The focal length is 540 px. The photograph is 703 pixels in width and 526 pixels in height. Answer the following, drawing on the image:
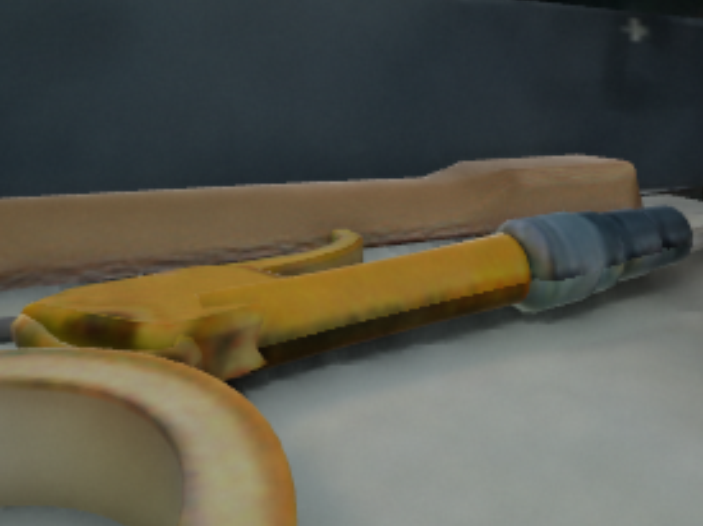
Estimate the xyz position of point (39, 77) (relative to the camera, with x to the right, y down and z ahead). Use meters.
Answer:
(-0.141, -0.086, 0.253)

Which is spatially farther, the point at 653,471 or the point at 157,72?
the point at 157,72

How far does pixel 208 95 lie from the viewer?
274mm

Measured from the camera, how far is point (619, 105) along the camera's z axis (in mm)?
345

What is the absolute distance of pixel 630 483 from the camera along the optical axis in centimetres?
9.3

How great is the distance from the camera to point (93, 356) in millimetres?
98

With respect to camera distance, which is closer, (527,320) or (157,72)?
(527,320)

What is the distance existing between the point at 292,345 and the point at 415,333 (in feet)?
0.132

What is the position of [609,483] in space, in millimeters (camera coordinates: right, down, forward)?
(44, 37, 94)

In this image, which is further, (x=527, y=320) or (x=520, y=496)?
(x=527, y=320)

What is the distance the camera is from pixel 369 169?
0.976ft

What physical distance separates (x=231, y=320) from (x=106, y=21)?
21.1 centimetres

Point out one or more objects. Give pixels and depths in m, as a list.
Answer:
- yellow masking tape roll [44, 448]: 0.094 m
- yellow air blow gun [269, 302]: 0.128 m

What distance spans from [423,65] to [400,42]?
0.062 feet

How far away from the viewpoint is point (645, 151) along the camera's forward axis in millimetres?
355

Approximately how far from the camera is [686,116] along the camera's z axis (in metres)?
0.366

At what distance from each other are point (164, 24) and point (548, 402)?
9.85 inches

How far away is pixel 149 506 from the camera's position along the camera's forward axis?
0.086 m
